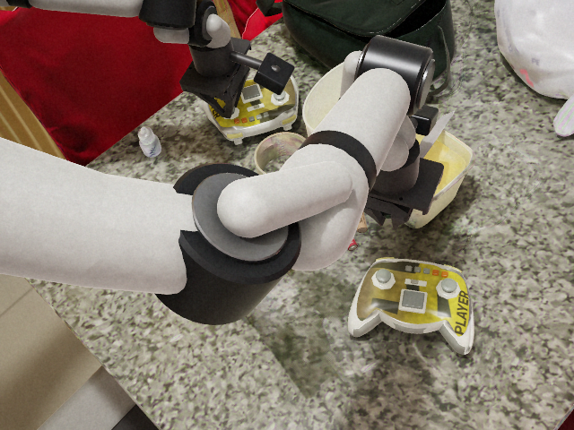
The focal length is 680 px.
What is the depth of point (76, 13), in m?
1.018
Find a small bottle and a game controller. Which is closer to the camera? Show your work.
Small bottle: pixel (149, 149), depth ≈ 102.3 cm
Game controller: pixel (404, 289), depth ≈ 82.1 cm
Depths: 82.1 < 102.3
Closer to the camera: game controller
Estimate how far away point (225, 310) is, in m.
0.420
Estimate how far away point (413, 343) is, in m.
0.831
